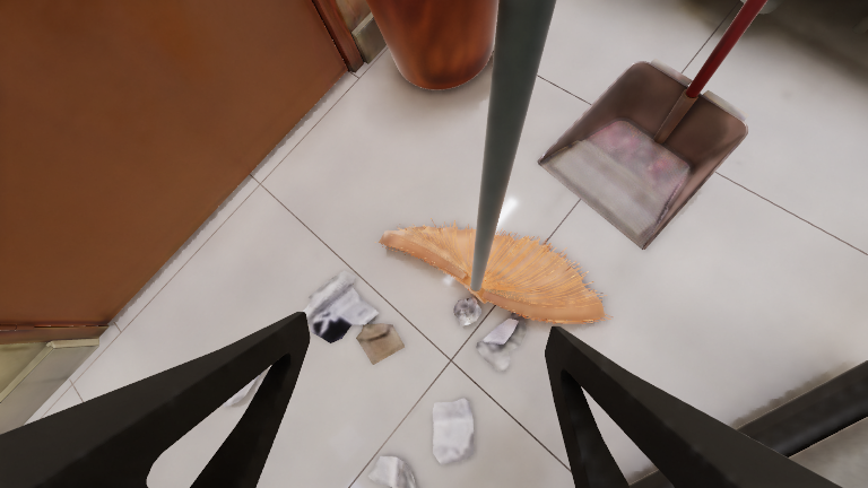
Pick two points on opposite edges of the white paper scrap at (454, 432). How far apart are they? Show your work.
Real size ≈ 7.0 cm
Opposite edges: (434, 432), (473, 432)
Size in pixels = 473 - 434 = 39 px
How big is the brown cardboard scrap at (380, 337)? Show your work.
Real size ≈ 7.4 cm
Opposite edges: (362, 348), (395, 329)
Size in pixels = √((395 - 362)² + (348 - 329)²) = 38 px
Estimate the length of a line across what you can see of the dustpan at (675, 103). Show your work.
Real size ≈ 21.3 cm
Opposite edges: (631, 63), (731, 153)
Size in pixels = √((731 - 631)² + (153 - 63)²) = 135 px
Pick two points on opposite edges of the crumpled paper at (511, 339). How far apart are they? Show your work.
Real size ≈ 9.5 cm
Opposite edges: (486, 361), (525, 327)
Size in pixels = √((525 - 486)² + (361 - 327)²) = 52 px
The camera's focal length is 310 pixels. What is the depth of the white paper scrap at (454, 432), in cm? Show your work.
Distance from the camera = focal length × real size / size in pixels = 310 × 7.0 / 39 = 55.6 cm
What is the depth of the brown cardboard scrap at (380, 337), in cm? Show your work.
Distance from the camera = focal length × real size / size in pixels = 310 × 7.4 / 38 = 60.4 cm
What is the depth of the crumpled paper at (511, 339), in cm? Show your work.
Distance from the camera = focal length × real size / size in pixels = 310 × 9.5 / 52 = 56.6 cm
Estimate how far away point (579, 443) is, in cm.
8.9
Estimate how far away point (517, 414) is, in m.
0.537
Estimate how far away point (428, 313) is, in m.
0.602
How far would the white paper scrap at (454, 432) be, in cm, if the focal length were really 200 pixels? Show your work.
Distance from the camera = focal length × real size / size in pixels = 200 × 7.0 / 39 = 35.9 cm
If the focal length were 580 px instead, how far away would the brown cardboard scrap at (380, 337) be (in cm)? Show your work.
Distance from the camera = focal length × real size / size in pixels = 580 × 7.4 / 38 = 112.9 cm
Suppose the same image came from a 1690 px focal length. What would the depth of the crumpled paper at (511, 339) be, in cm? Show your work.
Distance from the camera = focal length × real size / size in pixels = 1690 × 9.5 / 52 = 308.8 cm
